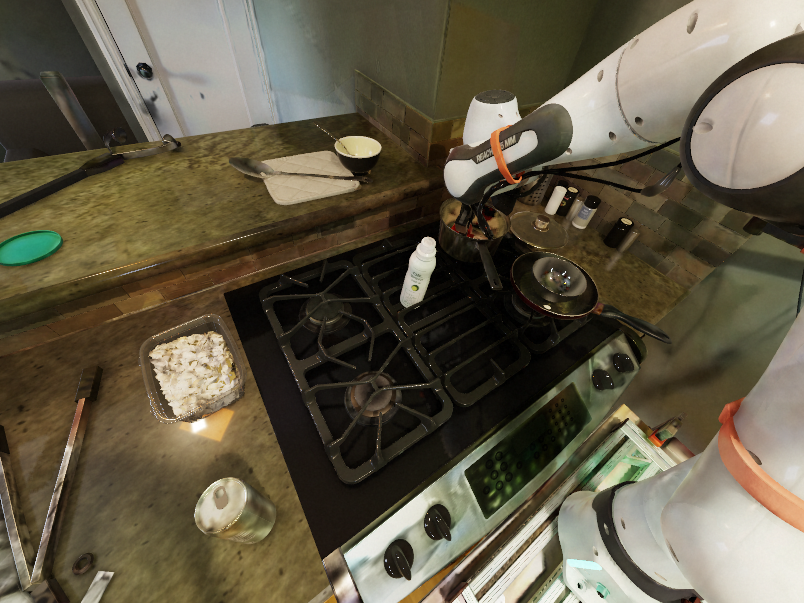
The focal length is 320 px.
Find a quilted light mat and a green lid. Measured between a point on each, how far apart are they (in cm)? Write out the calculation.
Quilted light mat: at (294, 188), depth ≈ 73.7 cm
Green lid: at (35, 247), depth ≈ 54.5 cm
Gap in the image plane ≈ 40.5 cm
Depth gap = 73.7 - 54.5 = 19.2 cm
Straight-line distance = √(gap in the image plane² + depth gap²) = √(40.5² + 19.2²) = 44.8 cm
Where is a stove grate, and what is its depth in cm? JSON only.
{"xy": [443, 314], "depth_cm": 72.5}
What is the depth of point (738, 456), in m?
0.253
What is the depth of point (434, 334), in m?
0.715
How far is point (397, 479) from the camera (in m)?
0.518
